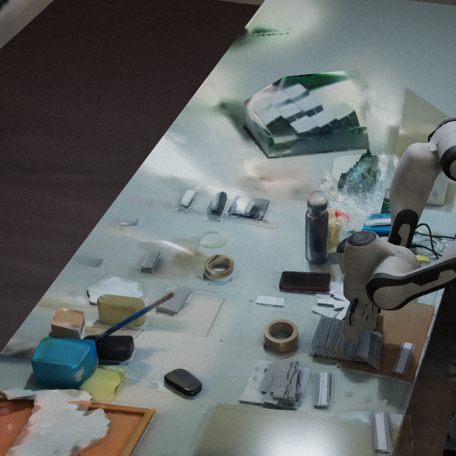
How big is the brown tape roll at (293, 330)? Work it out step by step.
Real span ≈ 9.9 cm
Edges: (264, 335), (298, 335)
Span in the image = 298 - 264 = 34 px
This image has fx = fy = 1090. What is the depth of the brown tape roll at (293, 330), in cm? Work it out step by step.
Depth = focal length * real span / span in the image = 1090 * 9.9 / 34 = 317.4 cm
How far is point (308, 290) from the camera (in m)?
3.39
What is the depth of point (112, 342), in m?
3.17
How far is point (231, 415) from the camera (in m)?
2.97
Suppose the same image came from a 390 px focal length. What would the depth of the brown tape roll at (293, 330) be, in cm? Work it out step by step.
Depth = focal length * real span / span in the image = 390 * 9.9 / 34 = 113.6 cm
